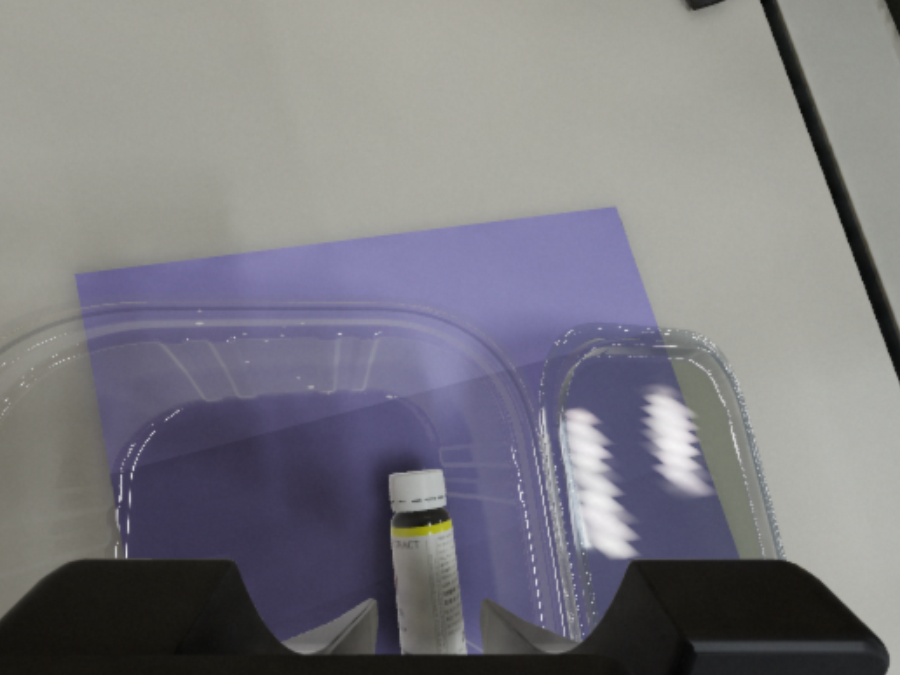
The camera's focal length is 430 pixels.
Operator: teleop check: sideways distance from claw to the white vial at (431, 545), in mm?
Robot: 1 to the right
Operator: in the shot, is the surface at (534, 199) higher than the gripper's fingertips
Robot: yes
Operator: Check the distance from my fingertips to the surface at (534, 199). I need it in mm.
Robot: 204
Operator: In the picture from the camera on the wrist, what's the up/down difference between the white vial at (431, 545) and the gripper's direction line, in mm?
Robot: 15 up
